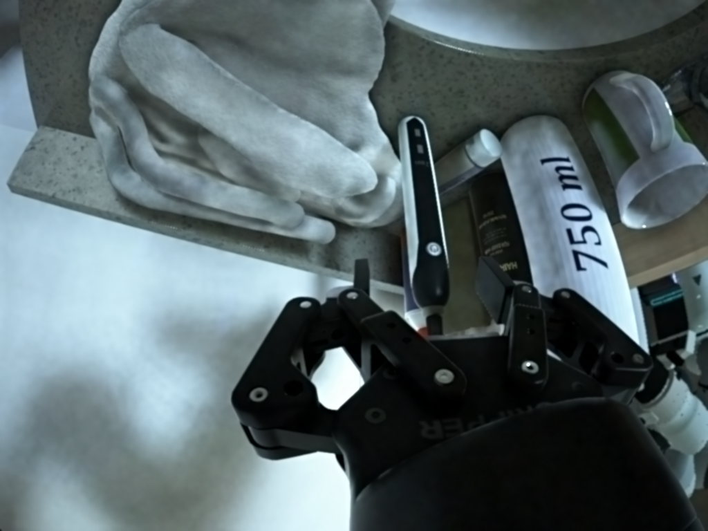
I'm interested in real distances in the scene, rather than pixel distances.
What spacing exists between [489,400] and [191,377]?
263mm

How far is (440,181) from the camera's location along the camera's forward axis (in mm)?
280

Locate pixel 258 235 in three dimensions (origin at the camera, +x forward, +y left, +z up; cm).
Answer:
(31.0, 9.9, 3.1)

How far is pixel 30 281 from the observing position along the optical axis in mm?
170

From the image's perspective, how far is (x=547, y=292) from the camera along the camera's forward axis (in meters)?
0.178

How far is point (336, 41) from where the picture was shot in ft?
0.511

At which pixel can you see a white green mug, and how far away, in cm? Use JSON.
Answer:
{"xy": [657, 171], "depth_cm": 12.1}

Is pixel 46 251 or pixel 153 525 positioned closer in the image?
pixel 153 525

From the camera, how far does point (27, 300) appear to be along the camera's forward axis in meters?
0.165

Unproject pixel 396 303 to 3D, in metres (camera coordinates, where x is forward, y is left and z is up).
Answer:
(0.426, -0.059, -0.052)

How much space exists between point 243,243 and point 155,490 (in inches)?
10.23

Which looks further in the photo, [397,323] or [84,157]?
[84,157]

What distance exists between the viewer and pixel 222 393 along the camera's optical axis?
25.8cm

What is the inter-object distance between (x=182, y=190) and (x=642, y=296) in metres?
0.414

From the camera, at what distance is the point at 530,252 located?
203 millimetres

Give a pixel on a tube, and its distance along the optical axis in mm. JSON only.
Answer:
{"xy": [462, 164], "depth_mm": 250}

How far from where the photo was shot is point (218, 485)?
0.221m

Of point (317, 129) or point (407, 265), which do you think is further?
point (407, 265)

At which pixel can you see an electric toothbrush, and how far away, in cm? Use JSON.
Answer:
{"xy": [429, 233], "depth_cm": 19.1}

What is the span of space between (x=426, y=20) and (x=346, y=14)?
98 millimetres
